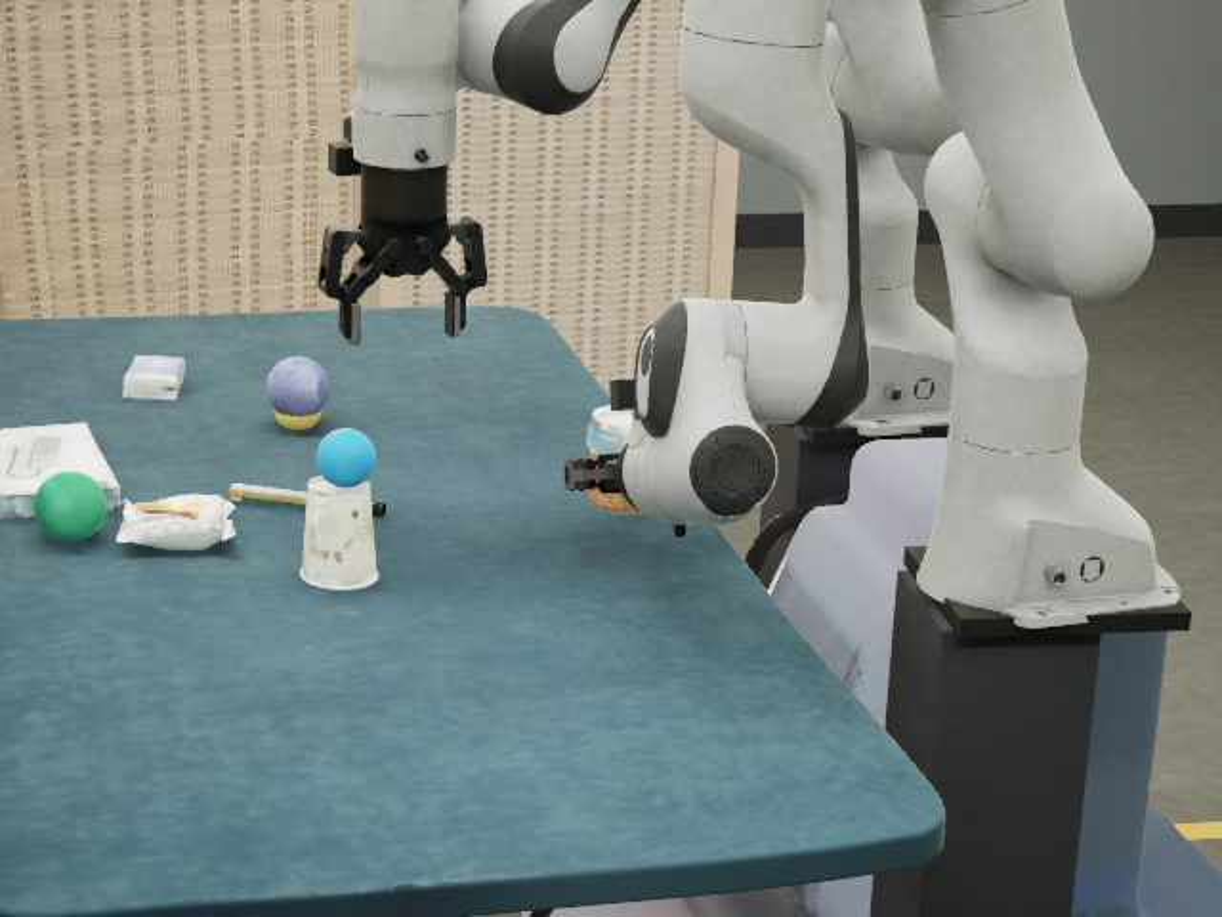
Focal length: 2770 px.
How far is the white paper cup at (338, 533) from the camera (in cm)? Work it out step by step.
Physical size ≈ 5.8 cm
Endpoints: (305, 531), (373, 536)
Apparent size = √((373 − 305)² + (536 − 531)²) = 68 px
Distance = focal length × physical size / apparent size = 2770 × 5.8 / 68 = 236.3 cm
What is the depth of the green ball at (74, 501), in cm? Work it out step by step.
Physical size ≈ 6.0 cm
Endpoints: (45, 531), (95, 481)
Apparent size = √((95 − 45)² + (531 − 481)²) = 71 px
Distance = focal length × physical size / apparent size = 2770 × 6.0 / 71 = 234.1 cm
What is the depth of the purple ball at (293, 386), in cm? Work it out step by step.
Physical size ≈ 6.3 cm
Endpoints: (265, 386), (330, 386)
Apparent size = 330 − 265 = 65 px
Distance = focal length × physical size / apparent size = 2770 × 6.3 / 65 = 268.5 cm
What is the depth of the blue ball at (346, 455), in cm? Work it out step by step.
Physical size ≈ 5.0 cm
Endpoints: (346, 427), (346, 487)
Apparent size = 487 − 427 = 60 px
Distance = focal length × physical size / apparent size = 2770 × 5.0 / 60 = 230.8 cm
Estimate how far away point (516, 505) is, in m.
2.562
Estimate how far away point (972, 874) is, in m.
2.402
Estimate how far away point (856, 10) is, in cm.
265.3
